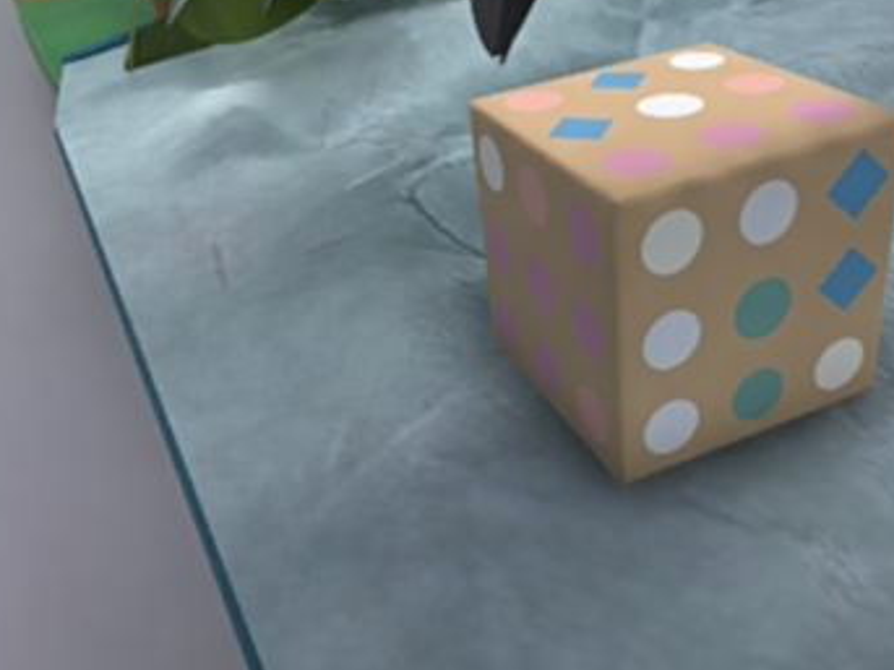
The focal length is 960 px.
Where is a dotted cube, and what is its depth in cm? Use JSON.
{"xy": [686, 306], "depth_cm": 15.6}
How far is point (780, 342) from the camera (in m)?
0.168
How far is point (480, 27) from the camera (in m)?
0.117
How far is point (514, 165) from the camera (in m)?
0.173
